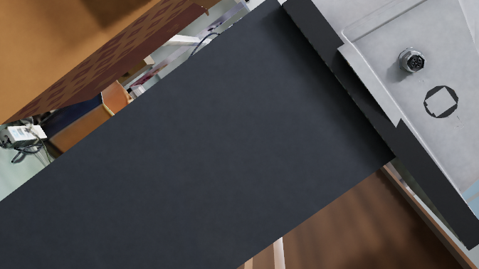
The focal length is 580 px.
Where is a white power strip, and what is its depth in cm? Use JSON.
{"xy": [14, 139], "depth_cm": 183.1}
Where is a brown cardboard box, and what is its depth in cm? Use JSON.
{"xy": [10, 6], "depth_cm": 70.2}
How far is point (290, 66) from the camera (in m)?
0.407
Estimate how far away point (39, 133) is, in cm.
201.7
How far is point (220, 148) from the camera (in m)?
0.414
